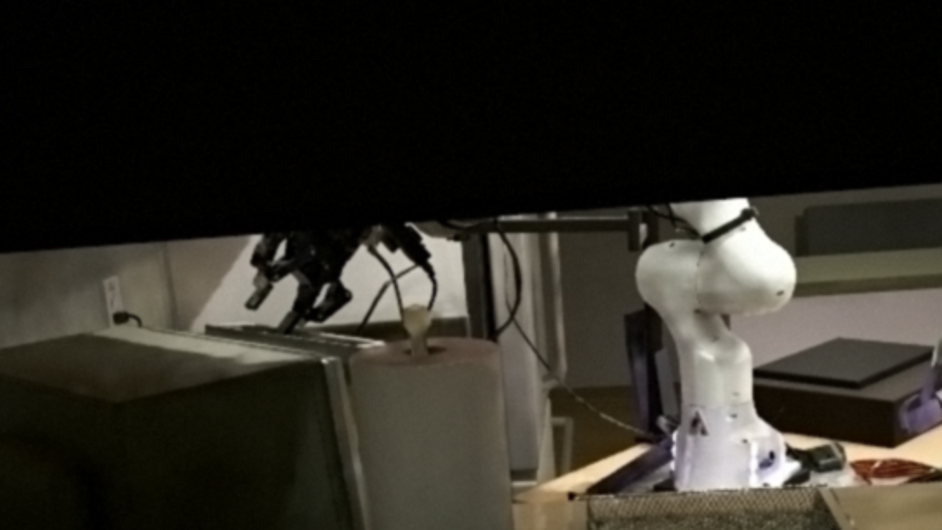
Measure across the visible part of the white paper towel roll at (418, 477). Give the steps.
Actual span ≈ 13.0 cm
Endpoints: (363, 482), (509, 470)
Span in the image = √((509 − 363)² + (482 − 470)²) = 146 px
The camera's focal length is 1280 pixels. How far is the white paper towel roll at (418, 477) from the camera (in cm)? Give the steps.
Depth = focal length × actual span ÷ span in the image = 1280 × 13.0 ÷ 146 = 114.0 cm
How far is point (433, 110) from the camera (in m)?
0.938
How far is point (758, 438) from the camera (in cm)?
199.0
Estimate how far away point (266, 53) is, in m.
0.935
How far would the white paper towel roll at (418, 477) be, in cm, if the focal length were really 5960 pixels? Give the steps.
Depth = focal length × actual span ÷ span in the image = 5960 × 13.0 ÷ 146 = 530.7 cm
